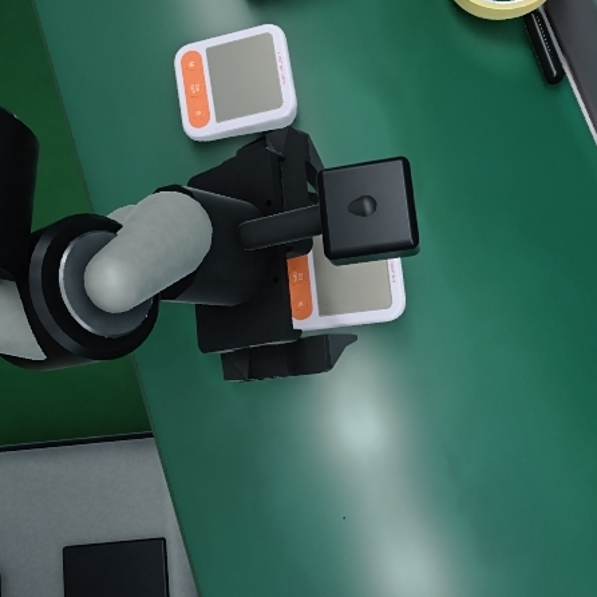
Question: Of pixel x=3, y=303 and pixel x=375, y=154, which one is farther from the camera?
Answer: pixel x=375, y=154

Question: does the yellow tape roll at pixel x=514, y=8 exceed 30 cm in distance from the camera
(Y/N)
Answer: Y

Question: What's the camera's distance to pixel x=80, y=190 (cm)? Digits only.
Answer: 120

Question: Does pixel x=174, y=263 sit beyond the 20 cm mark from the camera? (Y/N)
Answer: Y

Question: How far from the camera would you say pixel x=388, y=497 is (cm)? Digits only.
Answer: 41

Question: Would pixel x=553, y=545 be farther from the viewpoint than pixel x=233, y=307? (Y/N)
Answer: Y

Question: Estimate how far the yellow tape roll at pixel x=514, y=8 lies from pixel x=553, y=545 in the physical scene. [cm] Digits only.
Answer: 35

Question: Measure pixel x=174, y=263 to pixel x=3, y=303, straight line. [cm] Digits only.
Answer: 7

